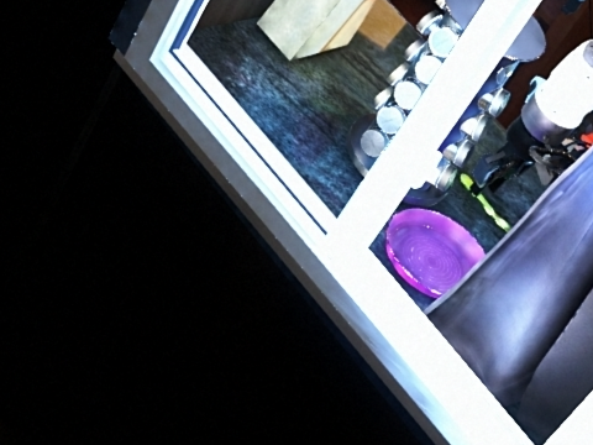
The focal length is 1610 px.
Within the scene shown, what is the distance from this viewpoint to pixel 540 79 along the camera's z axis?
263.1 cm

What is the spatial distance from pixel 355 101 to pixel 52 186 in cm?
54.6

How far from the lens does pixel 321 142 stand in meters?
2.65

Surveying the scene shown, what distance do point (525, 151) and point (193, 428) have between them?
73.2cm

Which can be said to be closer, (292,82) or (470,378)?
(470,378)

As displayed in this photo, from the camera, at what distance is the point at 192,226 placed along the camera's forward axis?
8.610 feet

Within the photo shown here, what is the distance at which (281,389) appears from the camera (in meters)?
2.57

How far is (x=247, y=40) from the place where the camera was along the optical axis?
9.020 feet

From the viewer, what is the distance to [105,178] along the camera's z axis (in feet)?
9.03

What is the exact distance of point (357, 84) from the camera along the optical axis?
2.80 metres

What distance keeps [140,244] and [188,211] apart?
0.483 feet

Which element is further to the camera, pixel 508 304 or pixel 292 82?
pixel 292 82

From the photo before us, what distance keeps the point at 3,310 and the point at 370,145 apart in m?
0.87

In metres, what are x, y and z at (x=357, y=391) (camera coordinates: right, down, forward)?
(0.093, 0.256, 2.446)

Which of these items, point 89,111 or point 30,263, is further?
point 30,263

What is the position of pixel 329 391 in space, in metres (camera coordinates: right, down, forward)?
(0.051, 0.261, 2.489)

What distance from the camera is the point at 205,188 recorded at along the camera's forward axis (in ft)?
8.46
